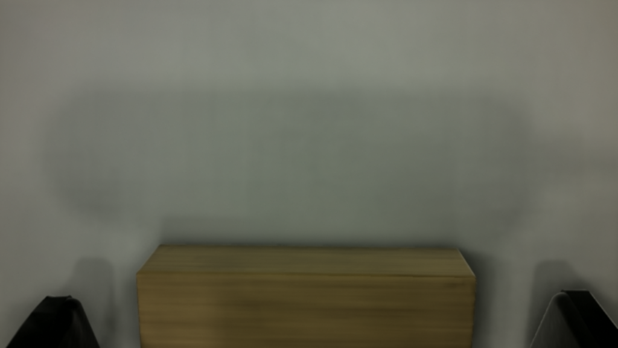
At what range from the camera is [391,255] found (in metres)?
0.109

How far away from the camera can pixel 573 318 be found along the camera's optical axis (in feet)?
0.317

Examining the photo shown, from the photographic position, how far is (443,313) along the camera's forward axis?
10.1 centimetres

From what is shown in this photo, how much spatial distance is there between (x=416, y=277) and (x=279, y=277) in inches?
0.90

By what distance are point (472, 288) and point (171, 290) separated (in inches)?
2.01

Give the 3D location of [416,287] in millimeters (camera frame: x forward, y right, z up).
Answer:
(100, 18, -19)

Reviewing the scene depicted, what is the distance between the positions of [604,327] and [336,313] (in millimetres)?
43

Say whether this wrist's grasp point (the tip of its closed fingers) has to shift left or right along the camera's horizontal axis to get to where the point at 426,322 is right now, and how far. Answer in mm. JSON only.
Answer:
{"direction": "right", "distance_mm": 19}

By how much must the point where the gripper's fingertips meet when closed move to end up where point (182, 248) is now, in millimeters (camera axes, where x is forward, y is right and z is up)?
(4, -25, 13)

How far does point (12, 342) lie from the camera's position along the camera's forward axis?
0.301 ft

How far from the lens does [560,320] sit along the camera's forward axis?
0.327ft

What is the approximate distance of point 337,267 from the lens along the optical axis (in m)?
0.103

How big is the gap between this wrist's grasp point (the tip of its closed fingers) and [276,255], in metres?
0.014

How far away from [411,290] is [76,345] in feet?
0.188

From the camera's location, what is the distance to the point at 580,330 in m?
0.094

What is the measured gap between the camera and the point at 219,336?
0.103m

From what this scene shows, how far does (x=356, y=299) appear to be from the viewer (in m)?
0.100

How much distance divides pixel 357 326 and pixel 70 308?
4.9 cm

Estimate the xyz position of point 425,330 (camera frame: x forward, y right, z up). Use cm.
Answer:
(10.1, 2.0, -2.7)

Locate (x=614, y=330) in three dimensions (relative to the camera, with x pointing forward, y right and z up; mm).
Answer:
(94, 48, -25)
